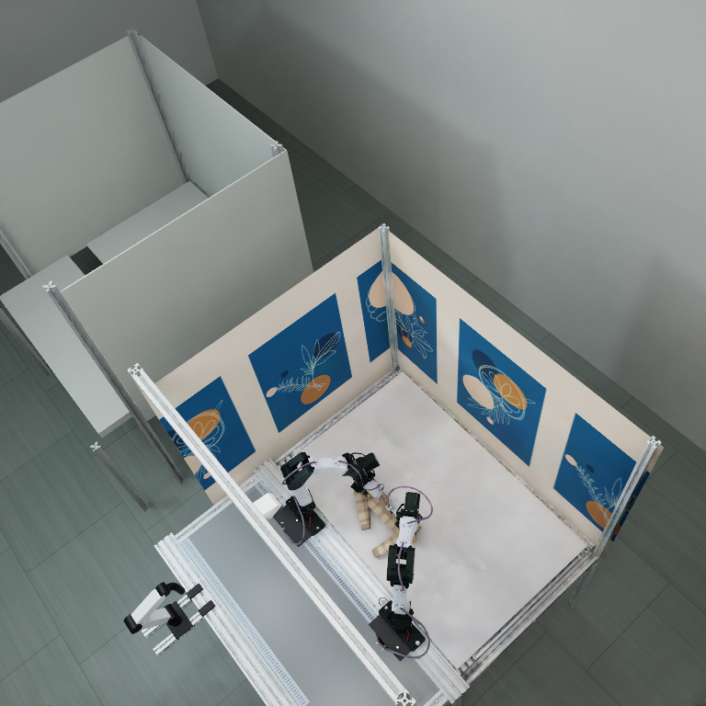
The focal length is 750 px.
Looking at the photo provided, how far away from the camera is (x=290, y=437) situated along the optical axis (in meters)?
3.361

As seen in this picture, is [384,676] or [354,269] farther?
[354,269]

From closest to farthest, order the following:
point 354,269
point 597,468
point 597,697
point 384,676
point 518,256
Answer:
point 384,676, point 597,468, point 354,269, point 597,697, point 518,256

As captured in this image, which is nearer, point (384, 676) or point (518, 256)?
point (384, 676)

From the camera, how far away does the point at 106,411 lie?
140.73 inches

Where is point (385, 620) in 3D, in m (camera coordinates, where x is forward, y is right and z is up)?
(2.895, 0.125, -1.026)

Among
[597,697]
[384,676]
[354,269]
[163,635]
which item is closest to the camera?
[384,676]

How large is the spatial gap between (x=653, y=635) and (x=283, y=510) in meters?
1.827

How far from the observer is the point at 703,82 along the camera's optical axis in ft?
8.780

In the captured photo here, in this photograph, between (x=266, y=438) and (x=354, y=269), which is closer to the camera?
(x=354, y=269)

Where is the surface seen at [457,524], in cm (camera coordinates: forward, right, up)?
(309.3, 42.8, -70.4)

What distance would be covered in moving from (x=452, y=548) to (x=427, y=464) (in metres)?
0.382

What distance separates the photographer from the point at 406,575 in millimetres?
2596

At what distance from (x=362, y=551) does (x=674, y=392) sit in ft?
6.246

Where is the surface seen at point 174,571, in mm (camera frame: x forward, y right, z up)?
(3104, -737, -900)

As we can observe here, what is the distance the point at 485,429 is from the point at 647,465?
0.938m

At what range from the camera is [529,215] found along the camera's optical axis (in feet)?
12.991

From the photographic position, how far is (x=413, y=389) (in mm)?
3474

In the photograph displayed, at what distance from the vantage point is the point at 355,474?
2987mm

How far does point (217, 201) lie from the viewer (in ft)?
9.914

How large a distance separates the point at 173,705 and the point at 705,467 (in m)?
2.904

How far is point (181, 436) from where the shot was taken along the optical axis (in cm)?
230.4

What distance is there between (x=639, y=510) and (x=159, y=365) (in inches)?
97.73
